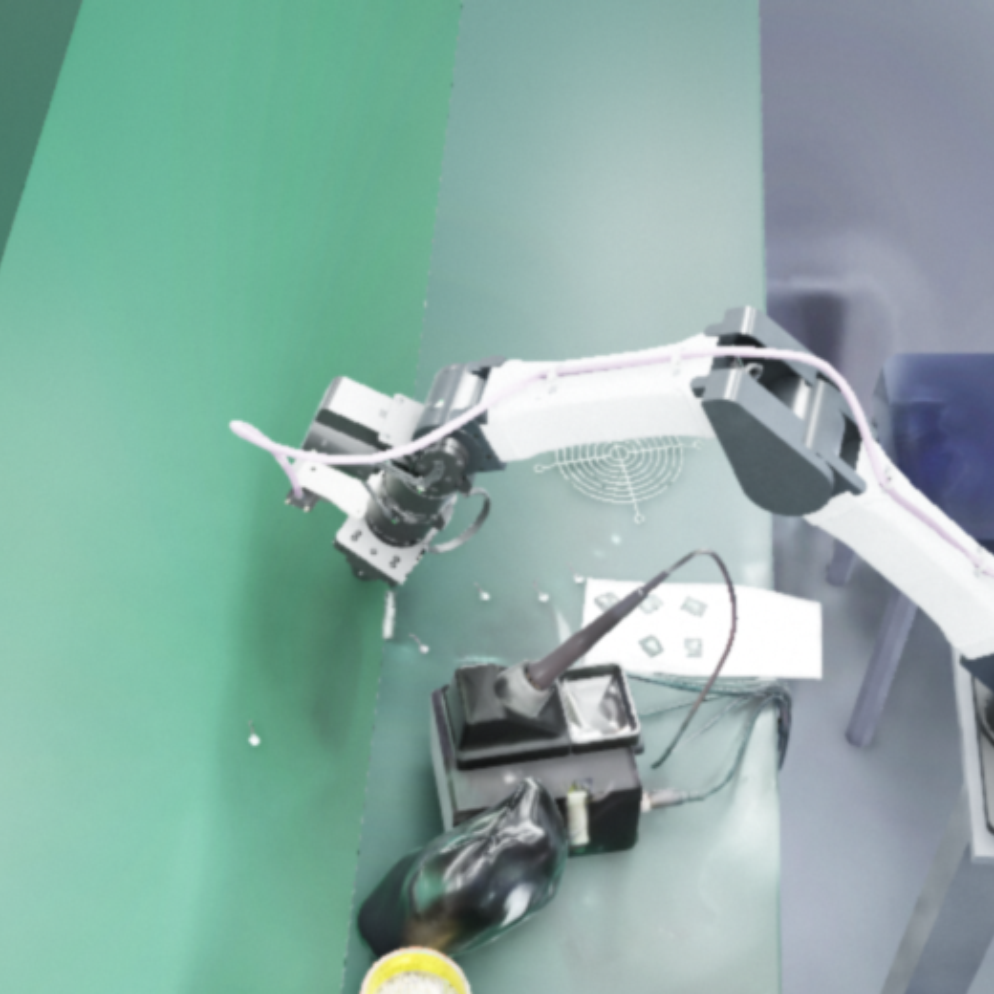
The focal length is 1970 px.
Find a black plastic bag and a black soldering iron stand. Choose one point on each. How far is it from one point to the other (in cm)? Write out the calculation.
Black plastic bag: at (507, 857), depth ≈ 143.5 cm
Black soldering iron stand: at (561, 717), depth ≈ 149.6 cm
Offset across the image ≈ 10.7 cm
Depth offset = 149.6 - 143.5 = 6.1 cm
Straight-line distance = √(offset across the image² + depth offset²) = √(10.7² + 6.1²) = 12.3 cm
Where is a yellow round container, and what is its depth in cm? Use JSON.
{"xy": [419, 960], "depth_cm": 147.1}
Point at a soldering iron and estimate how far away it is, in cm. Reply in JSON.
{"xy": [561, 658], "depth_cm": 144.3}
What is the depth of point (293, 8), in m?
2.230
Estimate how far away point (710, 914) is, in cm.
151.4
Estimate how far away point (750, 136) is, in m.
2.057
